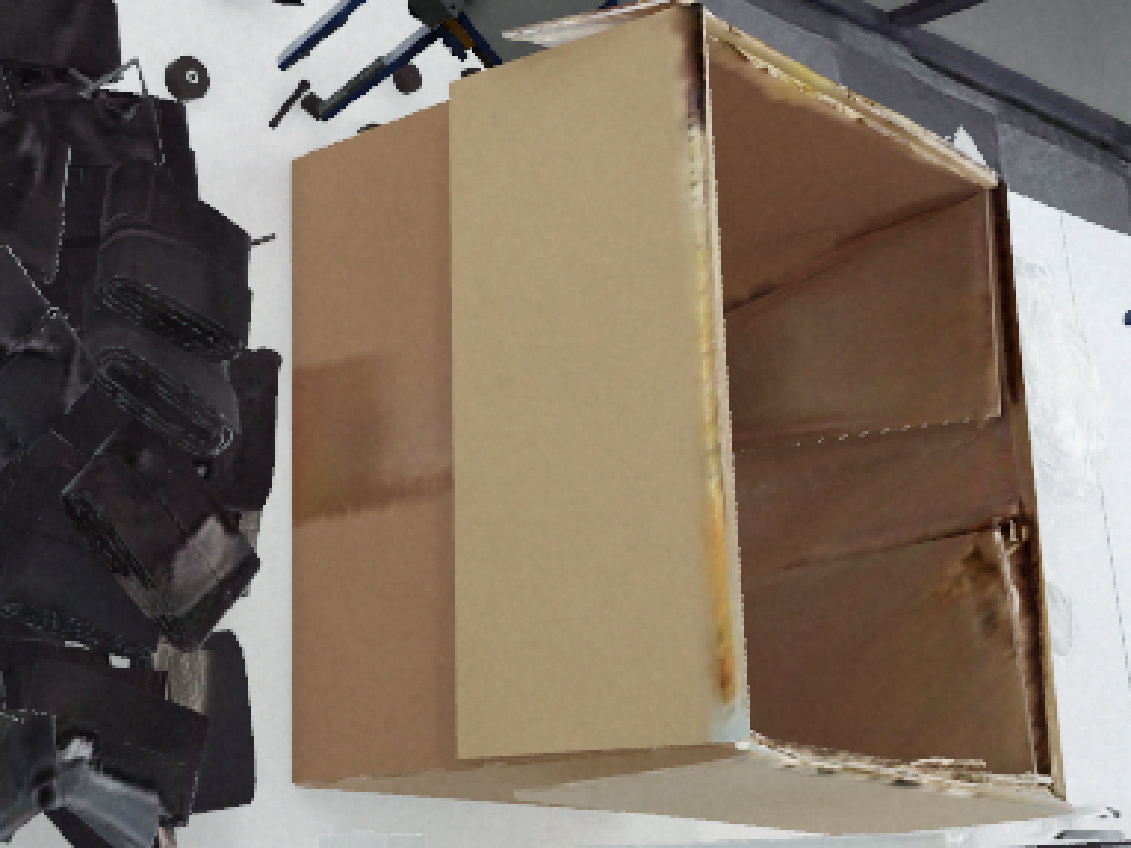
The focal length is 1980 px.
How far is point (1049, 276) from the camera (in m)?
1.876
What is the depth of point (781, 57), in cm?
106.7
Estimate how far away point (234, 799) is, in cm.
100.5
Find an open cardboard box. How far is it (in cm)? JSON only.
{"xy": [707, 415], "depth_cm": 94.1}
